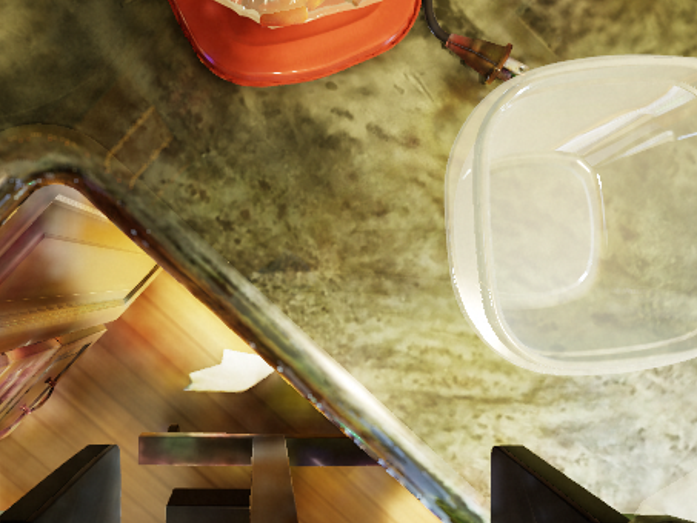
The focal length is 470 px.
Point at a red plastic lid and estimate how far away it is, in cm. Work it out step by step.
Pixel: (363, 28)
Opposite edges: (188, 39), (401, 39)
Apparent size = 401 - 188 = 213 px
Real size ≈ 13.6 cm
Distance from the camera = focal length · real size / apparent size = 470 · 13.6 / 213 = 30.0 cm
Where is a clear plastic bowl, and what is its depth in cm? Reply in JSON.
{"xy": [573, 226], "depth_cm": 32.0}
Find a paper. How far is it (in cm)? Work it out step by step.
Pixel: (239, 376)
Opposite edges: (227, 392), (229, 349)
Apparent size = √((229 - 227)² + (392 - 349)²) = 43 px
Real size ≈ 11.2 cm
Distance from the camera = focal length · real size / apparent size = 470 · 11.2 / 43 = 122.4 cm
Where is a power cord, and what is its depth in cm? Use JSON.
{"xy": [479, 60], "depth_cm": 29.7}
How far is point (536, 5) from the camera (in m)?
0.313
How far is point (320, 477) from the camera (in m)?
1.264
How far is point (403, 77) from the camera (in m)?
0.311
